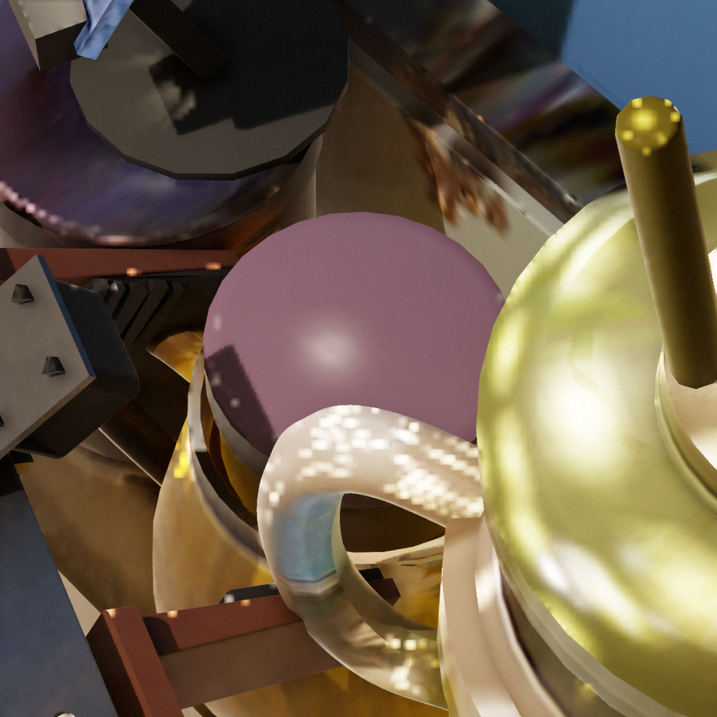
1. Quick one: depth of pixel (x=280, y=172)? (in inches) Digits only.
22.0
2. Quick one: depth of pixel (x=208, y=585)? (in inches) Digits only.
22.0
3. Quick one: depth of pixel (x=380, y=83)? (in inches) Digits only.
23.3
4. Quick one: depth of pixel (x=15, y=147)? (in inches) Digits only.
22.0
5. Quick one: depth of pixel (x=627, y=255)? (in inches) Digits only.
15.8
